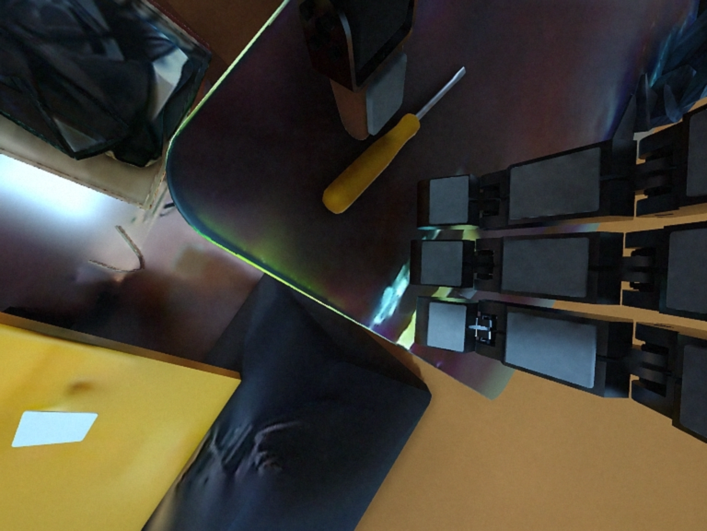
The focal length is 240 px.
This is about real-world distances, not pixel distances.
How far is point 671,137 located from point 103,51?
0.507 metres

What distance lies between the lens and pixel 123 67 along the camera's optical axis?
304 mm

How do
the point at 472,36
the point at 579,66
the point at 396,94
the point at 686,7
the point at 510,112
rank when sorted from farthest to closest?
the point at 686,7
the point at 579,66
the point at 510,112
the point at 472,36
the point at 396,94

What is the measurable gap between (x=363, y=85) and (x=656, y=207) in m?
0.121

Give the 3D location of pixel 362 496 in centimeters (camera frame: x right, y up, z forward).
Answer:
(1.5, -38.8, 40.4)

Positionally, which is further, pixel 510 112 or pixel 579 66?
pixel 579 66

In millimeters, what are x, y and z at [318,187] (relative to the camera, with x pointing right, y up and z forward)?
(-19, 41, 128)

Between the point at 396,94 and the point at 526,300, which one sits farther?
the point at 526,300

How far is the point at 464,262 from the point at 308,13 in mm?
133

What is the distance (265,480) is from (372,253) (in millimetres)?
313

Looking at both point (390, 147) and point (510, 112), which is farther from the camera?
point (510, 112)

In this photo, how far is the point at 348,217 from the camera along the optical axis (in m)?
0.142

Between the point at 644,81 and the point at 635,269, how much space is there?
0.435 metres

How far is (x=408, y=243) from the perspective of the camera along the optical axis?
0.577 feet

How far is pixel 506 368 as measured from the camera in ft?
1.191

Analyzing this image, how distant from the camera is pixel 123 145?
32.8cm

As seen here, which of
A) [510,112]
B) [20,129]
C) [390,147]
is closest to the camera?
[390,147]

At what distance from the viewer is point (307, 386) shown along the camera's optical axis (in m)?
0.299

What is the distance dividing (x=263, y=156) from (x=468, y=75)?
0.151 metres

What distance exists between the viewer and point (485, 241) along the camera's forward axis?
0.141 meters

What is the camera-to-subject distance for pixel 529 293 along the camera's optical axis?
12.0cm

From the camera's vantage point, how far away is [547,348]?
0.110 meters

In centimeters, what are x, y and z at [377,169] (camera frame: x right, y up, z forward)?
(1.3, 5.1, 12.8)
